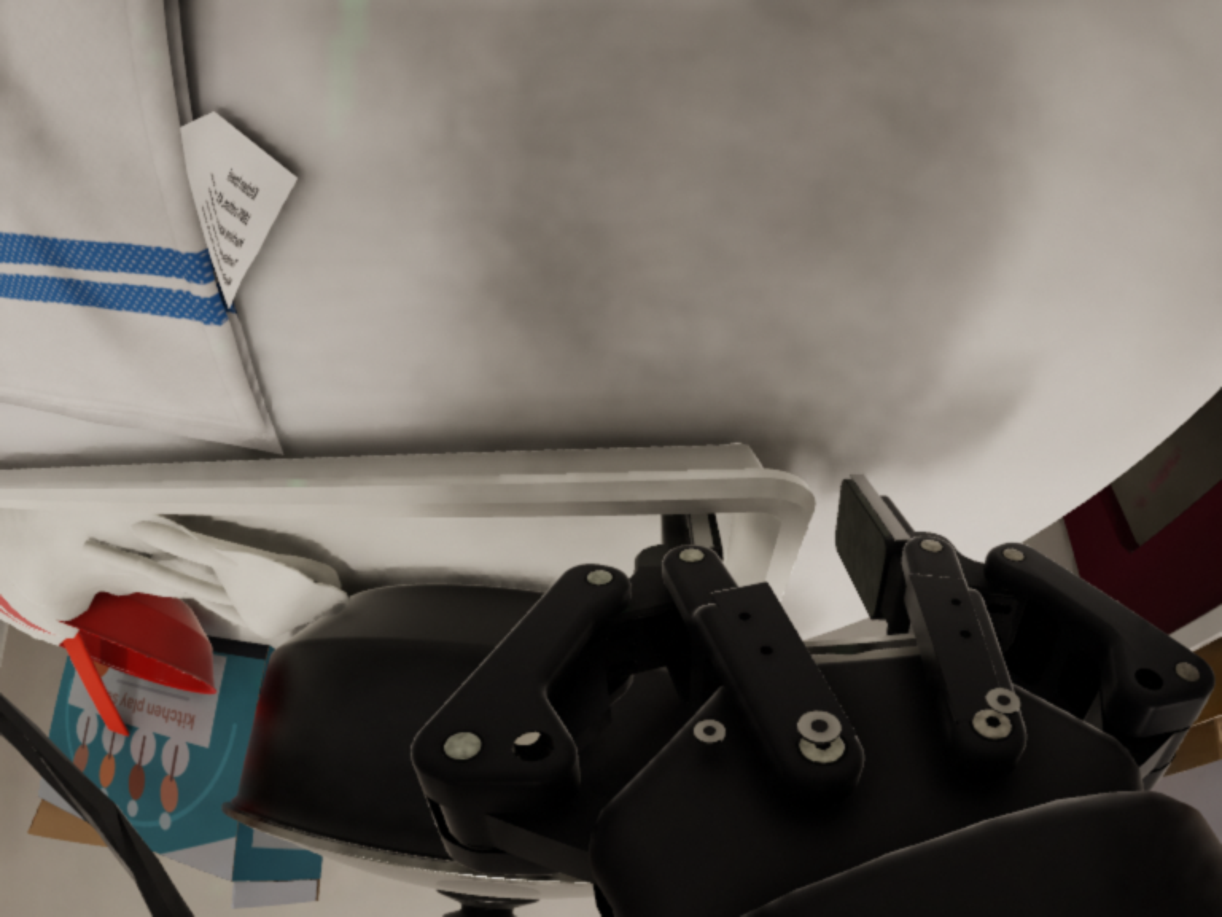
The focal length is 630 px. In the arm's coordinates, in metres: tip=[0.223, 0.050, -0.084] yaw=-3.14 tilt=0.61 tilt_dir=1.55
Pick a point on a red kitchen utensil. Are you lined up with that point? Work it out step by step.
Red kitchen utensil: pixel (73, 643)
Spot straight below the gripper: (768, 469)
Gap right in the image ≈ -0.389 m
Gap up in the image ≈ -0.128 m
Image right, in the arm's axes = (cos(yaw), sin(yaw)) = (cos(-3.14), sin(-3.14)) = (-1.000, -0.002)
Image up, in the arm's axes = (-sin(yaw), cos(yaw)) = (0.002, -1.000)
Move = gap right · image right + gap up · image up = -0.389 · (-1.000, -0.002) + (-0.128) · (0.002, -1.000) = (0.389, 0.129) m
Goal = tip + move = (0.223, 0.050) + (0.389, 0.129) = (0.612, 0.179) m
Length of the move = √(0.389² + 0.129²) = 0.410 m
Lined up (within 0.02 m)? 0.410 ≥ 0.02, so no
